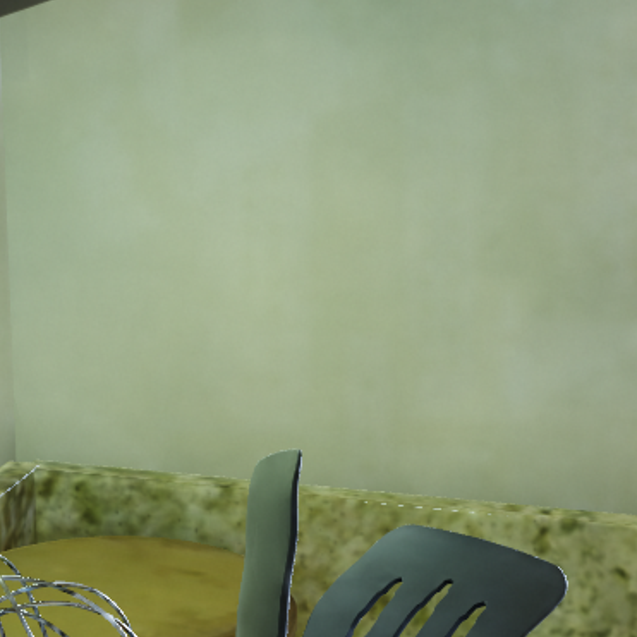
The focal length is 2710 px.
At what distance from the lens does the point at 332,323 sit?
4.847 ft

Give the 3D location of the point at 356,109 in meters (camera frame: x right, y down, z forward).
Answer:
(0.020, -0.112, 1.443)

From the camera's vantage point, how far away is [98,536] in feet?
5.01

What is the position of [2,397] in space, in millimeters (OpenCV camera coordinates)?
(-179, 45, 1532)

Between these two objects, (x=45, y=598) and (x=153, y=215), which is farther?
(x=153, y=215)

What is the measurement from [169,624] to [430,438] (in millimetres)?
205

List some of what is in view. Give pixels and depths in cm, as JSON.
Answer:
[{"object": "dark grey spatula", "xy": [261, 591], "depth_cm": 90.5}]

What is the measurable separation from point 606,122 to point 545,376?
14.3cm

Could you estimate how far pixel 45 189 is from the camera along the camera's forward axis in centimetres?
151.0

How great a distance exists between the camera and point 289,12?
144.2 centimetres

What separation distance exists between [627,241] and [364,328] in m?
0.15

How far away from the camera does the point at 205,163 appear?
1.48m

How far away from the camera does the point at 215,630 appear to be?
134.0cm

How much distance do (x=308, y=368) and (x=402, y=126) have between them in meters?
0.15

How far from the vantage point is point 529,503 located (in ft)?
4.82

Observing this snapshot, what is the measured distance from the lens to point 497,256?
1440 mm
